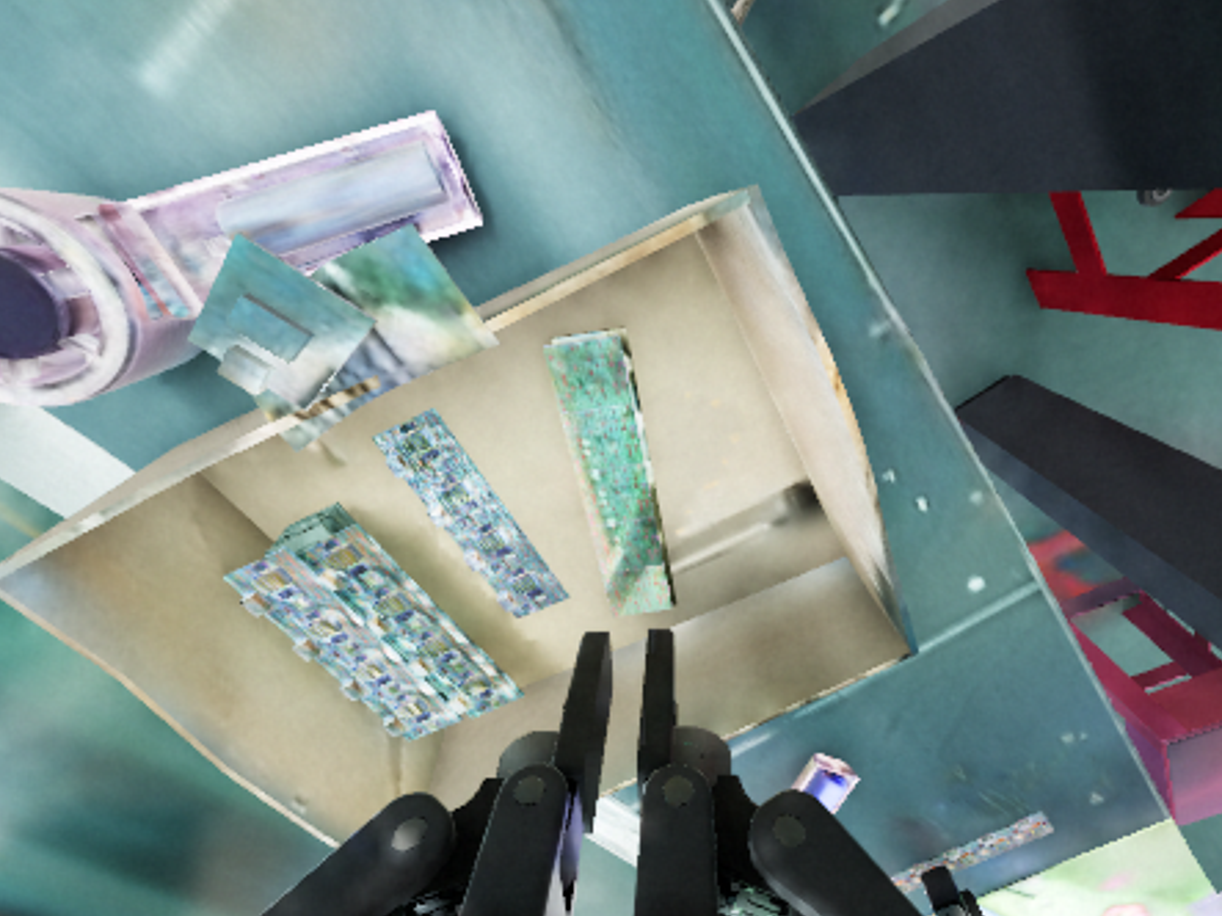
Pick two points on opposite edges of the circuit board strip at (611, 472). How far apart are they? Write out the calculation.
Actual size ~ 3.4 cm
Edges: (576, 479), (650, 465)
Apparent size = sqrt((650 - 576)**2 + (479 - 465)**2) = 75 px
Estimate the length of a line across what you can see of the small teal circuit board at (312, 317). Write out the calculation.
Actual size ~ 5.3 cm
Edges: (217, 369), (432, 253)
Apparent size = sqrt((432 - 217)**2 + (369 - 253)**2) = 244 px
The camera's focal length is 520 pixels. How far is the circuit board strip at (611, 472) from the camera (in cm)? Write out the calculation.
Distance = focal length * actual size / apparent size = 520 * 3.4 / 75 = 23.6 cm
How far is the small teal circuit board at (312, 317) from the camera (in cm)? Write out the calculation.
Distance = focal length * actual size / apparent size = 520 * 5.3 / 244 = 11.3 cm
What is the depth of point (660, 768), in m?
0.095
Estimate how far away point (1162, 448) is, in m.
0.707
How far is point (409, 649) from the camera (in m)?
0.235
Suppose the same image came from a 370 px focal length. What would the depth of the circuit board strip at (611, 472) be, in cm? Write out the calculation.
Distance = focal length * actual size / apparent size = 370 * 3.4 / 75 = 16.8 cm
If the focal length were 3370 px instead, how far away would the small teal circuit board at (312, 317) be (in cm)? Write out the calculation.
Distance = focal length * actual size / apparent size = 3370 * 5.3 / 244 = 73.2 cm
